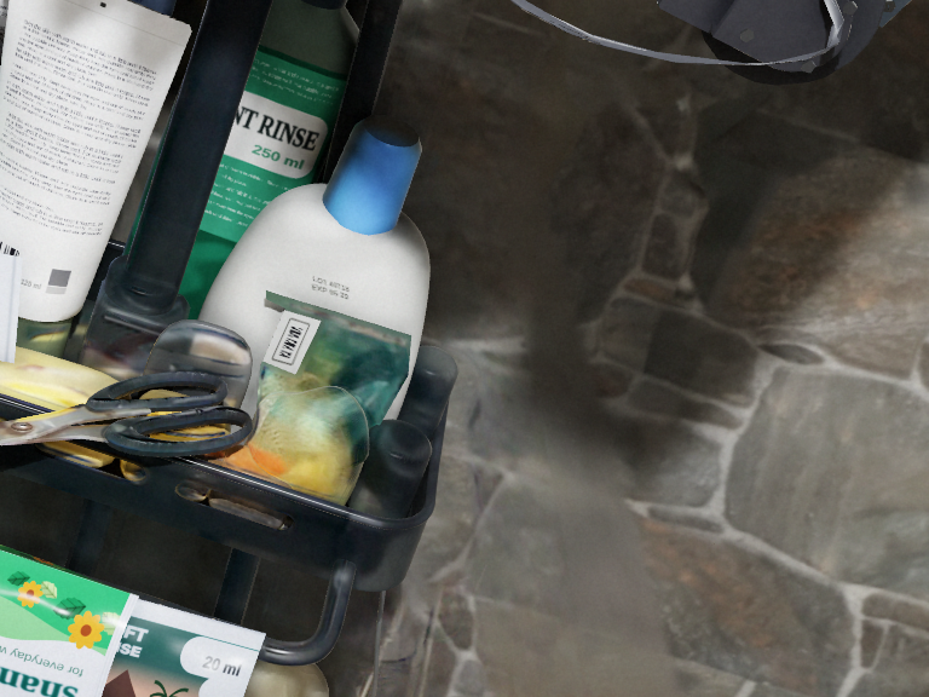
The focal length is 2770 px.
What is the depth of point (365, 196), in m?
1.172
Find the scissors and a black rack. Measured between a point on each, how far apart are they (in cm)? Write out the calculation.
Scissors: pixel (35, 431), depth ~ 114.1 cm
Black rack: pixel (327, 539), depth ~ 117.8 cm
Gap in the image plane ~ 12.7 cm
Depth gap = 117.8 - 114.1 = 3.7 cm
Straight-line distance = sqrt(gap in the image plane**2 + depth gap**2) = sqrt(12.7**2 + 3.7**2) = 13.2 cm
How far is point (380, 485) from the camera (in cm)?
120.6
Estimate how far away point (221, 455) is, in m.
1.178
